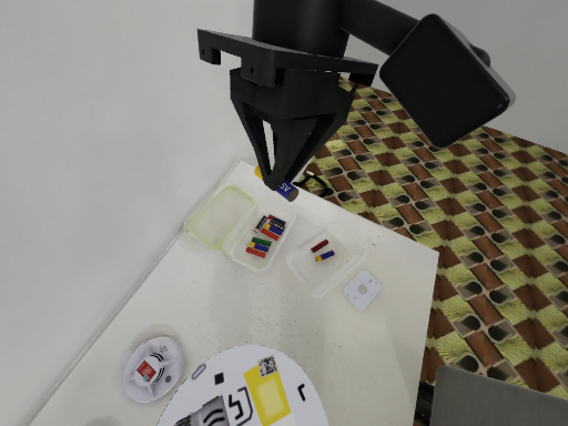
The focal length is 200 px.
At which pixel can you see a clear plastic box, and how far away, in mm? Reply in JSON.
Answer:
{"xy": [312, 279], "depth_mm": 483}

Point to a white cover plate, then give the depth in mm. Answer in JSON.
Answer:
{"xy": [359, 301], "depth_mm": 466}

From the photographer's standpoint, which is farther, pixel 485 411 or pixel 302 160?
pixel 485 411

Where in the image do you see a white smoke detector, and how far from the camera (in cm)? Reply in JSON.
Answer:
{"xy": [166, 357], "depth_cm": 38.0}

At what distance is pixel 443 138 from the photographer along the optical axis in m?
0.07

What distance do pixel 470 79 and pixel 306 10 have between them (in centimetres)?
7.7

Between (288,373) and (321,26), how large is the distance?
7.76 inches

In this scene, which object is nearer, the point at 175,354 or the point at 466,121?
the point at 466,121

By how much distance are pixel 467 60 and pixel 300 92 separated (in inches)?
2.54

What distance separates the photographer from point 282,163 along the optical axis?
149mm

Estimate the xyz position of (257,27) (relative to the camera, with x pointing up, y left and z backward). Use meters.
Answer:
(0.098, 0.014, -0.108)

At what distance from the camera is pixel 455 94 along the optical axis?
0.07 meters

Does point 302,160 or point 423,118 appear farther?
point 302,160

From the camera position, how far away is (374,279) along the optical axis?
1.608ft

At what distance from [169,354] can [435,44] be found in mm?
522

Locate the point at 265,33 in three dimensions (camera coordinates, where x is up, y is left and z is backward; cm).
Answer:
(9.3, 1.0, -10.6)

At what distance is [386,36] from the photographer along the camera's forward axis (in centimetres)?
8.7

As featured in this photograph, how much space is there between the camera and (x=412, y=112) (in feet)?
0.26

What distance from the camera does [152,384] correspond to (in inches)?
14.04

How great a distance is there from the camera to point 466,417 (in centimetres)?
33.1
